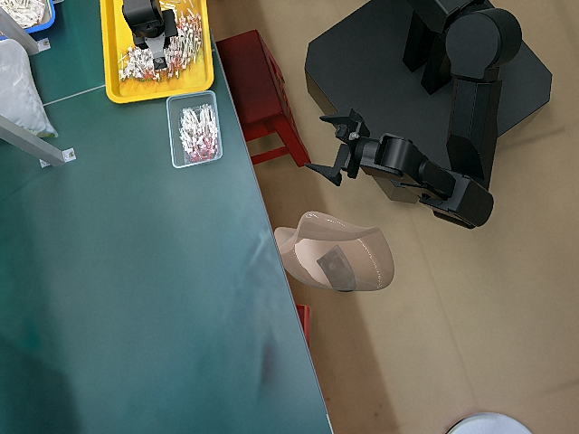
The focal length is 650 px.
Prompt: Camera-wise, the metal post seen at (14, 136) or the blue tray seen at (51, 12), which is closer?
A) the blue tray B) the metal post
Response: B)

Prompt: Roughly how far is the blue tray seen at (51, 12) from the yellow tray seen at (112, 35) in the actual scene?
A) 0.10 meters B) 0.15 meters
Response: B)

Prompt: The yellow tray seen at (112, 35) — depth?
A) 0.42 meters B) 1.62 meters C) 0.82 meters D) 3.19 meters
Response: B)

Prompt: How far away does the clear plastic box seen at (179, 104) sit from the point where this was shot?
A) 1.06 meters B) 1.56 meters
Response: B)

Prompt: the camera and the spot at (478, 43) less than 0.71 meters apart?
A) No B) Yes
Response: A)

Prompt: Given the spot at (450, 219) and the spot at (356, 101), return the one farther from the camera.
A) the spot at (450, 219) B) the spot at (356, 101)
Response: B)

